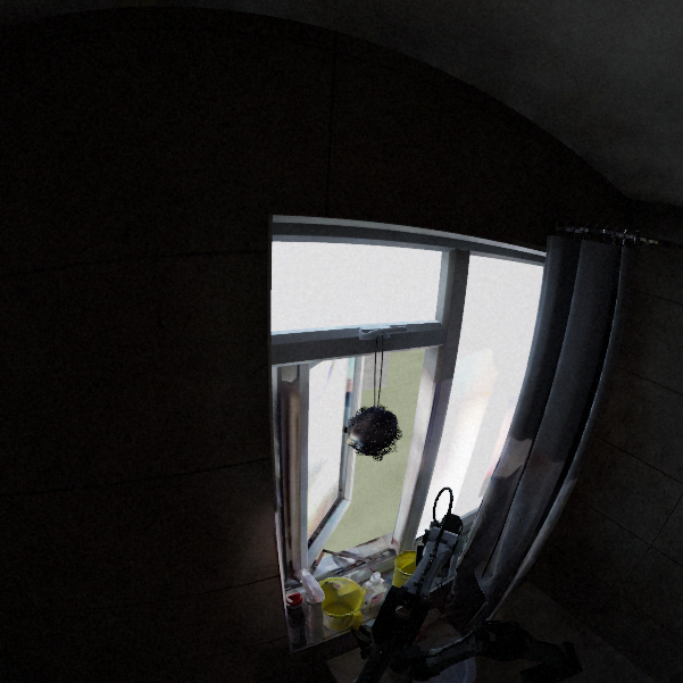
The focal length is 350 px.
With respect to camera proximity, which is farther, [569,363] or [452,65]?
[569,363]

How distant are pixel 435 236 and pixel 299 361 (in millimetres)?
401

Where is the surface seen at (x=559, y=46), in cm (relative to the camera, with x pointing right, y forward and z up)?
(29.3, 28.9, 40.4)

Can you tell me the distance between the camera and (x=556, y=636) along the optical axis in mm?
1064

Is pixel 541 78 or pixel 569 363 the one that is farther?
pixel 569 363

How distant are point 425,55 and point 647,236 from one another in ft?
1.718

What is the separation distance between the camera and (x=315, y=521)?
3.570ft

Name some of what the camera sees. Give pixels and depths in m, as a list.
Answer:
- black bath pouf [374, 424]: 0.700 m
- grey shower curtain [531, 514]: 0.732 m

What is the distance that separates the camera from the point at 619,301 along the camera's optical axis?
536mm

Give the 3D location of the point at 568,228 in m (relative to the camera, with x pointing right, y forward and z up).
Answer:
(0.508, 0.647, 0.259)

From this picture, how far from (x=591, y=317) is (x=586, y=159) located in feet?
1.576

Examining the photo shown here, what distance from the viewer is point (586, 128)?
52.1 cm

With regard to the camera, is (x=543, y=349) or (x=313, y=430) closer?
(x=543, y=349)

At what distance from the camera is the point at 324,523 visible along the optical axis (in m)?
1.143

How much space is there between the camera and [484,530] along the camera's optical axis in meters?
0.821

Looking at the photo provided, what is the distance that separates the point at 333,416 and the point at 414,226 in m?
0.727

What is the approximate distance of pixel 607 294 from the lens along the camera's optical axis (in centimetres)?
57.6

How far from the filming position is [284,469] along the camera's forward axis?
0.813 m
